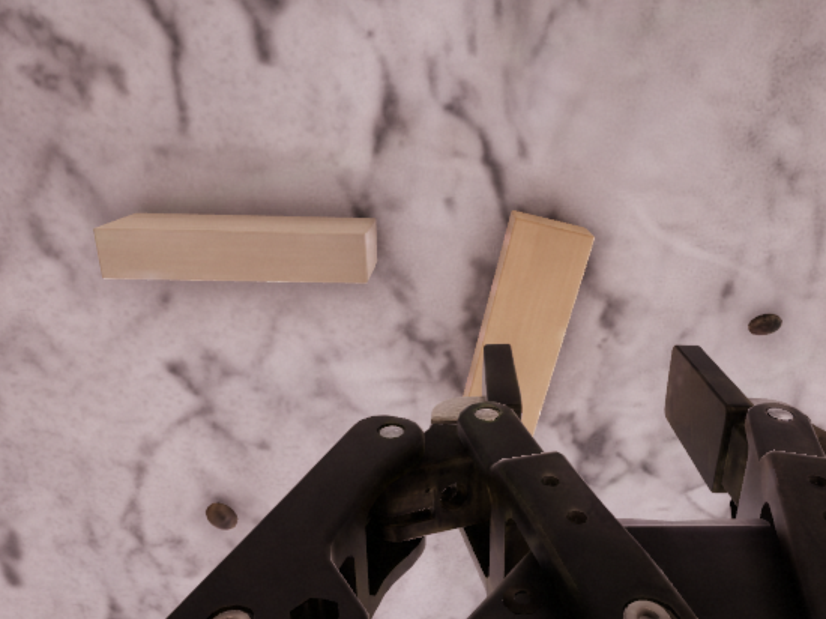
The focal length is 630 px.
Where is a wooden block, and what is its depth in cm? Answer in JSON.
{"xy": [284, 242], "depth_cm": 17.8}
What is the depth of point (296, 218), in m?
0.196
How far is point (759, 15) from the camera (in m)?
0.186
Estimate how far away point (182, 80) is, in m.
0.186
